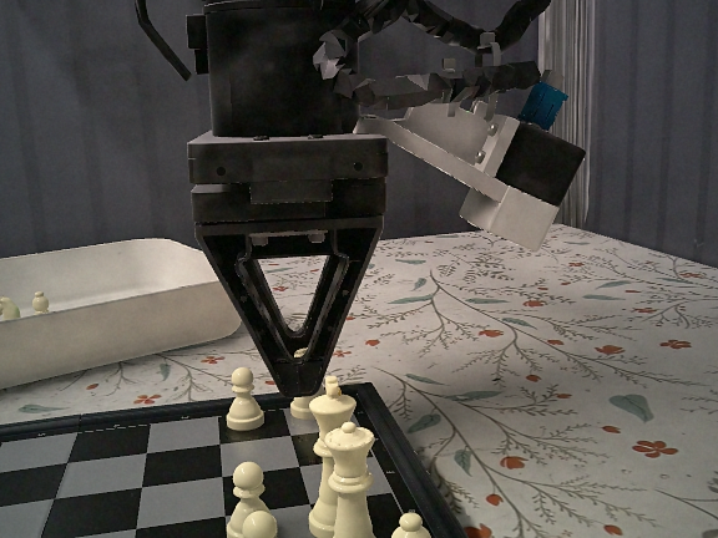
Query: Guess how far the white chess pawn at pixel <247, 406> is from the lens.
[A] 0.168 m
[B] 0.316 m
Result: [B]
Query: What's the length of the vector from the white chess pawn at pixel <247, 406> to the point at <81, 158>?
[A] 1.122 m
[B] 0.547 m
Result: [B]
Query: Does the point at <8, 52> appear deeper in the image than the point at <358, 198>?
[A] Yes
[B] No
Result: [A]
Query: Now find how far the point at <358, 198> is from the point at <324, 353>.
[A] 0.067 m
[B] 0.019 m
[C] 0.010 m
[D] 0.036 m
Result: [A]
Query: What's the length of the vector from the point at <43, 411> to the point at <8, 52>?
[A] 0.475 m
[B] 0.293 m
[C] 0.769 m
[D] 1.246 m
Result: [A]
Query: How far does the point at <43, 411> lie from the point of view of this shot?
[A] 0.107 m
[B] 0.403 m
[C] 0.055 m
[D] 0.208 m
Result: [B]
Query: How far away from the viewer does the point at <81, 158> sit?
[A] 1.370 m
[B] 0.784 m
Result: [B]
